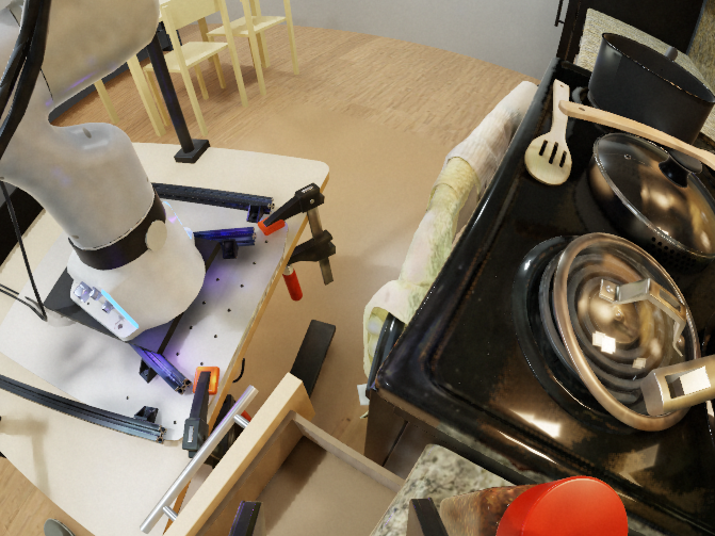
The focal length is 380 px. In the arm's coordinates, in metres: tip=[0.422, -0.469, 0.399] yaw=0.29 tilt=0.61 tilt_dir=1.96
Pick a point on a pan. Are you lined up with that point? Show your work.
Pan: pixel (639, 193)
Spot straight below the gripper: (351, 514)
Gap right in the image: about 0.308 m
Gap up in the image: about 0.243 m
Image right, in the arm's axes = (cos(yaw), sin(yaw)) = (cos(0.29), sin(0.29)) = (0.958, 0.286)
Image up, in the arm's axes = (-sin(yaw), cos(yaw)) = (-0.286, 0.958)
Move = gap right * image right + gap up * image up = 0.308 * (0.958, 0.286) + 0.243 * (-0.286, 0.958) = (0.226, 0.321) m
New position = tip + move = (0.422, -0.469) + (0.226, 0.321) = (0.648, -0.148) m
Distance to move = sqrt(0.226^2 + 0.321^2) = 0.393 m
Lined up (within 0.02 m)? 0.393 >= 0.02, so no
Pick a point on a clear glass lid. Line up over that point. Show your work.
Clear glass lid: pixel (612, 345)
Spot straight below the gripper: (351, 514)
Gap right in the image: about 0.195 m
Gap up in the image: about 0.090 m
Image right, in the arm's axes = (cos(yaw), sin(yaw)) = (cos(0.29), sin(0.29)) = (0.958, 0.286)
Image up, in the arm's axes = (-sin(yaw), cos(yaw)) = (-0.286, 0.958)
Move = gap right * image right + gap up * image up = 0.195 * (0.958, 0.286) + 0.090 * (-0.286, 0.958) = (0.161, 0.142) m
New position = tip + move = (0.422, -0.469) + (0.161, 0.142) = (0.583, -0.327) m
Distance to move = sqrt(0.161^2 + 0.142^2) = 0.215 m
Lined up before moving (within 0.02 m)? 0.215 >= 0.02, so no
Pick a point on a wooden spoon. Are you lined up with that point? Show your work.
Wooden spoon: pixel (538, 171)
Spot straight below the gripper: (351, 514)
Gap right in the image: about 0.216 m
Gap up in the image: about 0.305 m
Image right, in the arm's axes = (cos(yaw), sin(yaw)) = (cos(0.29), sin(0.29)) = (0.958, 0.286)
Image up, in the arm's axes = (-sin(yaw), cos(yaw)) = (-0.286, 0.958)
Move = gap right * image right + gap up * image up = 0.216 * (0.958, 0.286) + 0.305 * (-0.286, 0.958) = (0.120, 0.354) m
New position = tip + move = (0.422, -0.469) + (0.120, 0.354) = (0.542, -0.115) m
Distance to move = sqrt(0.120^2 + 0.354^2) = 0.374 m
Lined up (within 0.02 m)? 0.374 >= 0.02, so no
